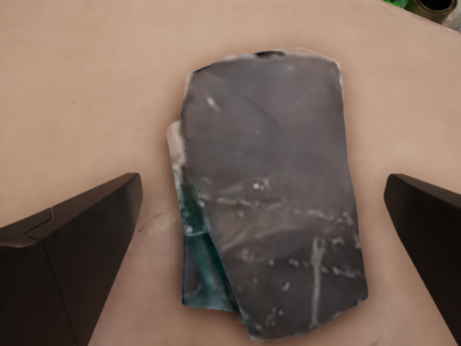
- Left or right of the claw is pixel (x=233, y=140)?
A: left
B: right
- A
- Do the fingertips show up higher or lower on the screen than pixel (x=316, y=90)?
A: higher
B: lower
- B
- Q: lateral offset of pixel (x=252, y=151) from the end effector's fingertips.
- left: 0.4 cm
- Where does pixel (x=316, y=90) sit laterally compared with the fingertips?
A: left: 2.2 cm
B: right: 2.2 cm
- B
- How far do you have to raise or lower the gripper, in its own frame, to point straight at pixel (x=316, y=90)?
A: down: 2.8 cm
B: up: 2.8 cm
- B
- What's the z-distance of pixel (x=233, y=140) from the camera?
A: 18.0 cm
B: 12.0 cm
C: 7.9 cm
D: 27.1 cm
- B
